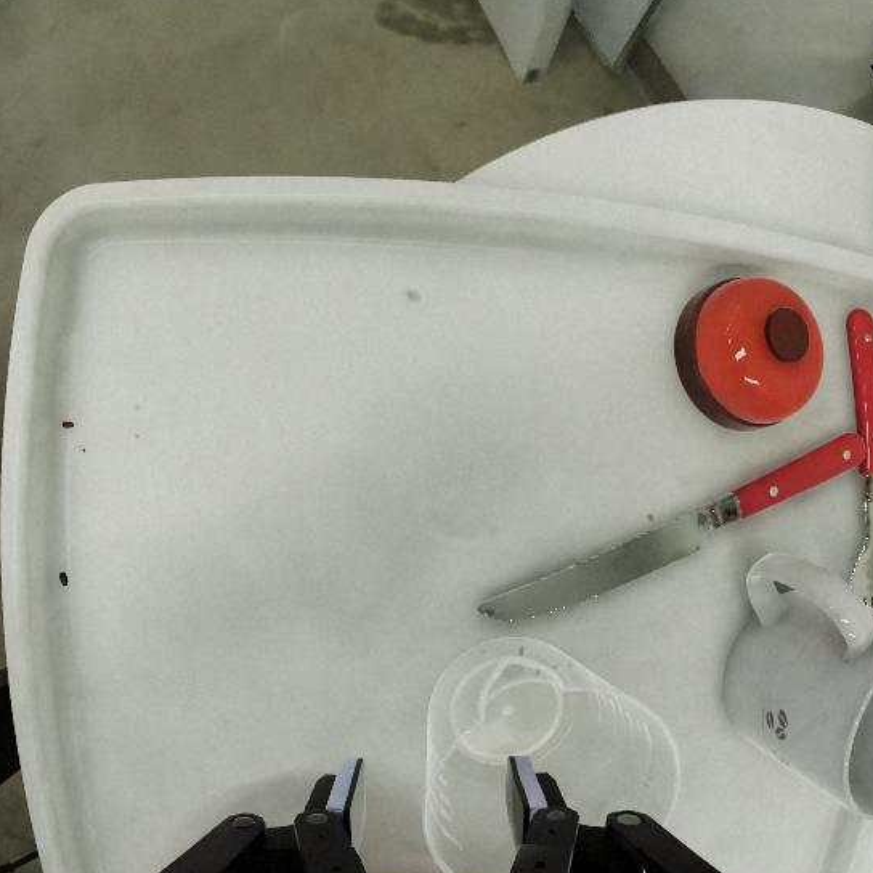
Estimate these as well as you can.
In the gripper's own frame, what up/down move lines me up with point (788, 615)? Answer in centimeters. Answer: 3.6 cm up
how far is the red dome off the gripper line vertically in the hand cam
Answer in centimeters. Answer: 14.8 cm up
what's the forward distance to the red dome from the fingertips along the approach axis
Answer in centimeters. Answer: around 3.9 cm
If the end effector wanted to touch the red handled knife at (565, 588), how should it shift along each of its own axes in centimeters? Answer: 5.4 cm to the right / 5.3 cm up / 6.2 cm forward
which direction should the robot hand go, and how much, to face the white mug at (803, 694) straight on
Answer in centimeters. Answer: 14.3 cm to the right / 1.4 cm up
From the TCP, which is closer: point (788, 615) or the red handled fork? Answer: point (788, 615)
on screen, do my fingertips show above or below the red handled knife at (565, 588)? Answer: below
